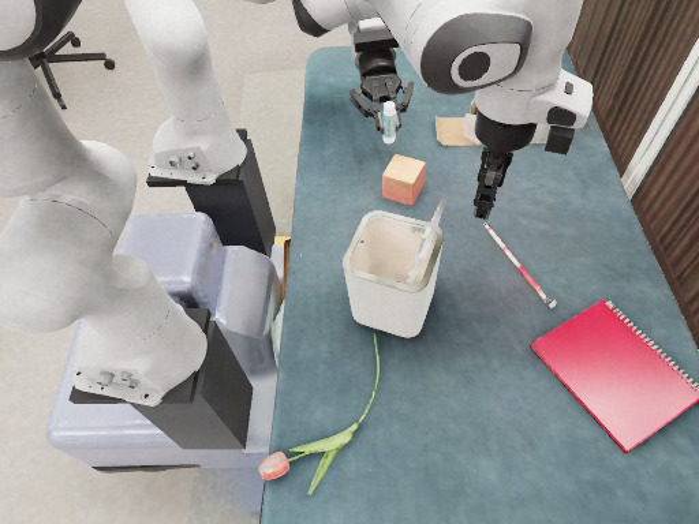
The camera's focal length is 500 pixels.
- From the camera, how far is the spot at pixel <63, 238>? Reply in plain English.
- Looks like 53.1 cm.
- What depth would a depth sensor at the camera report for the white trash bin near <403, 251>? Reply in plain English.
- That's 88.5 cm.
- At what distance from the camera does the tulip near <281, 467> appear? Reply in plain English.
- Somewhere near 72.1 cm.
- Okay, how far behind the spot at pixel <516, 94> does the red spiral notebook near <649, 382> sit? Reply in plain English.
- The gap is 23.5 cm.
